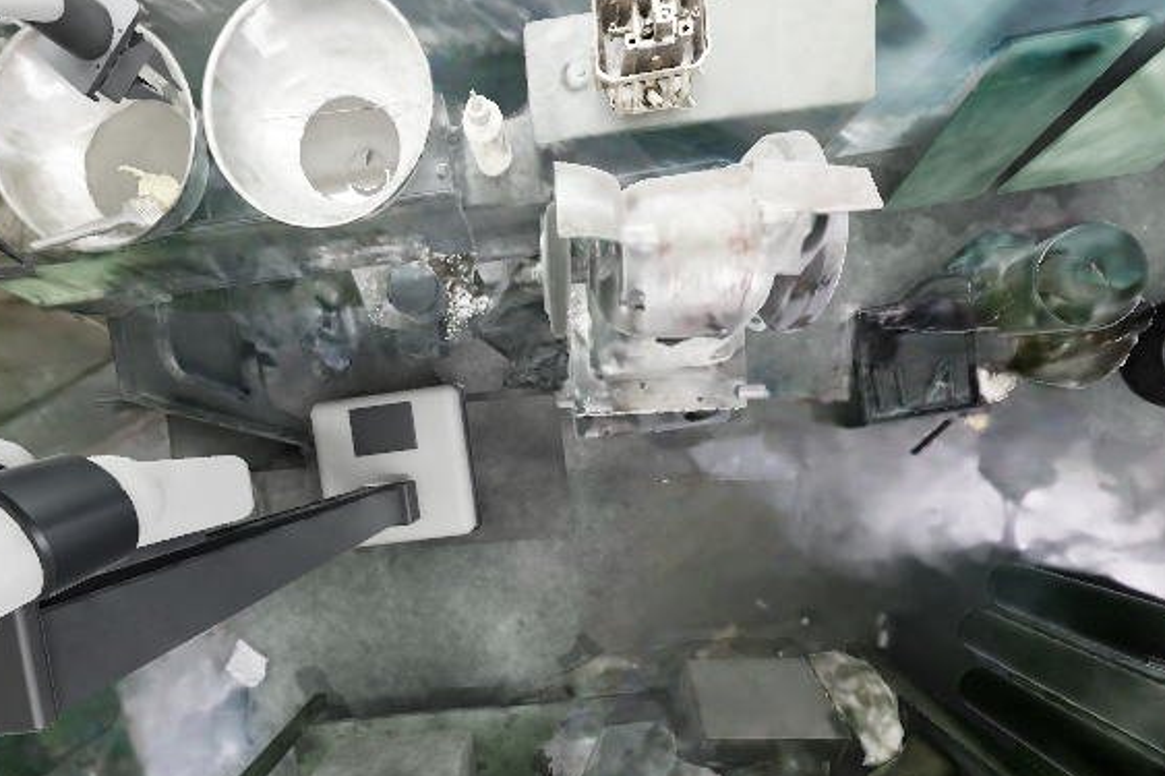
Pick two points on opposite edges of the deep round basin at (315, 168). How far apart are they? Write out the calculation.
Real size ~ 31.3 cm
Opposite edges: (201, 101), (434, 101)
Size in pixels = 434 - 201 = 233 px
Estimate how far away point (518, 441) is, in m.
1.593
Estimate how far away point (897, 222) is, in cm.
148.8
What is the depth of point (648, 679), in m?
1.495
